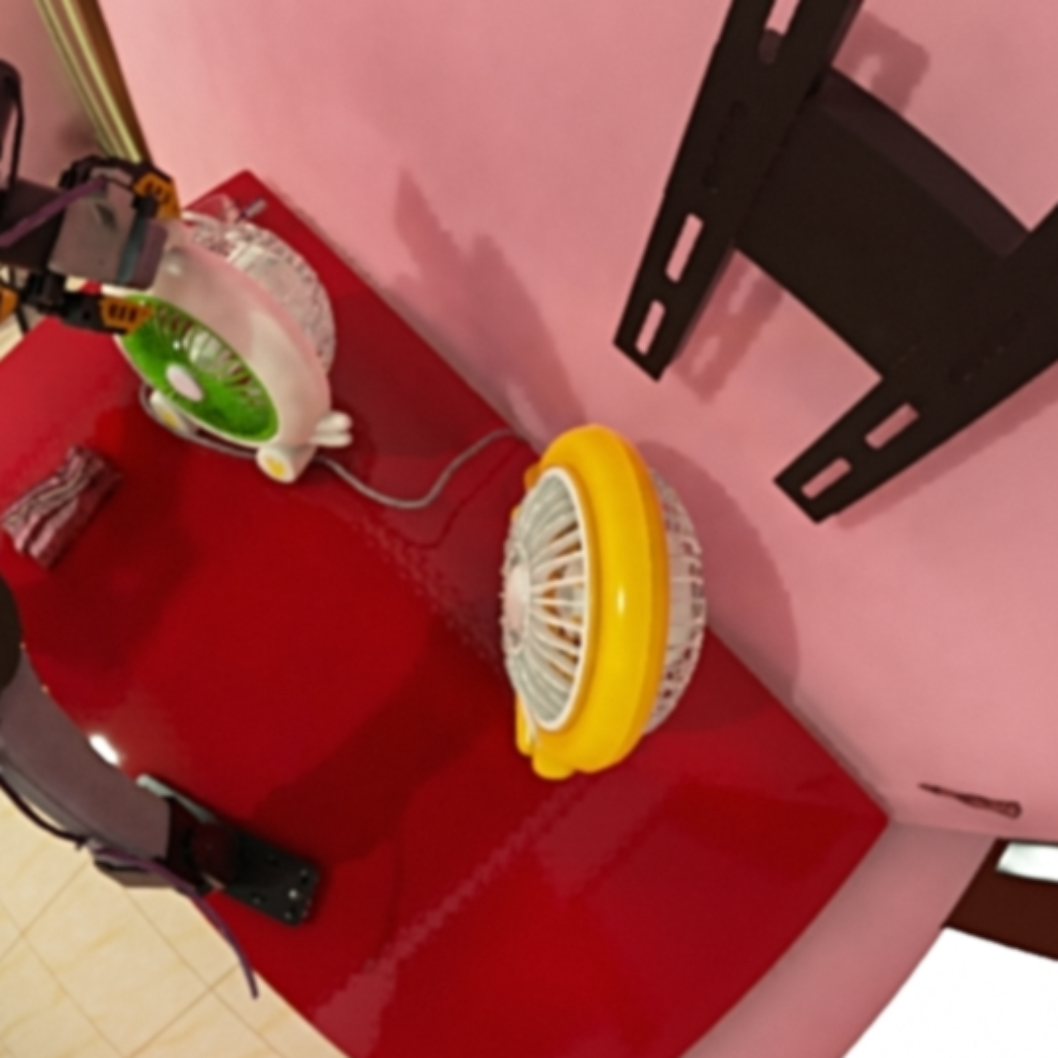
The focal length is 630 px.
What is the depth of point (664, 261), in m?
0.272
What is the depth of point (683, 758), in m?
0.557
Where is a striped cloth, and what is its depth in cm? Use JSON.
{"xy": [42, 535], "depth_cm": 52.7}
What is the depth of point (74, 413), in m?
0.584
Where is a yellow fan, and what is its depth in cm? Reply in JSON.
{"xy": [593, 553], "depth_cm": 35.5}
